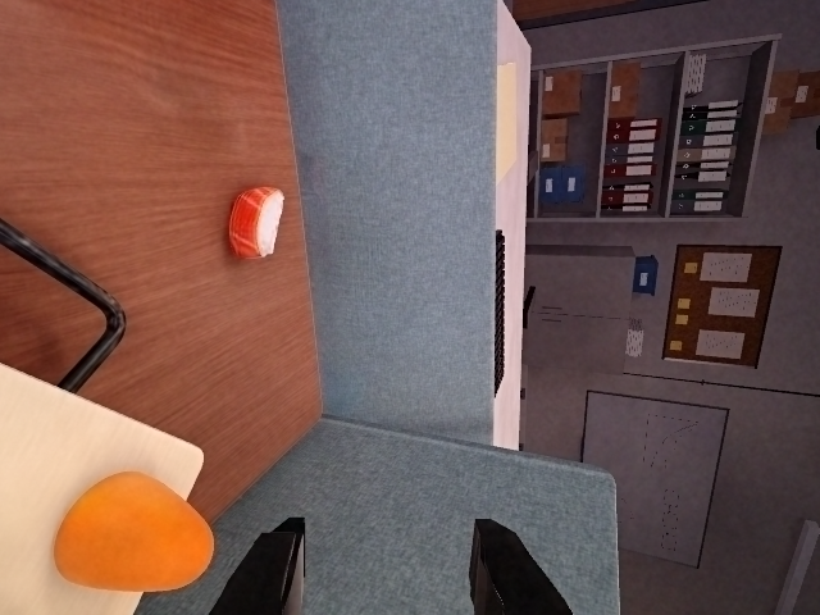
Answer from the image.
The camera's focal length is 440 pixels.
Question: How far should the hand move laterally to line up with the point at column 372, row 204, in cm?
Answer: 4 centimeters to the left

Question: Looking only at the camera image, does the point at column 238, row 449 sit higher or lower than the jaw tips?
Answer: higher

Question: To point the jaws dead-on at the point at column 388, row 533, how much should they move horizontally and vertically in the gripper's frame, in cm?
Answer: 1 centimeter to the left / 13 centimeters down

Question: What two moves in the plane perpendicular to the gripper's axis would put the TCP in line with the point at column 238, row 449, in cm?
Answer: 13 centimeters to the left / 8 centimeters down

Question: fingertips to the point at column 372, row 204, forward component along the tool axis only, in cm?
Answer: 37 centimeters

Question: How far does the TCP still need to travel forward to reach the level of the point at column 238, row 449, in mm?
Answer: 207 millimeters

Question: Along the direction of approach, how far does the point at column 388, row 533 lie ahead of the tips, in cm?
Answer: 18 centimeters

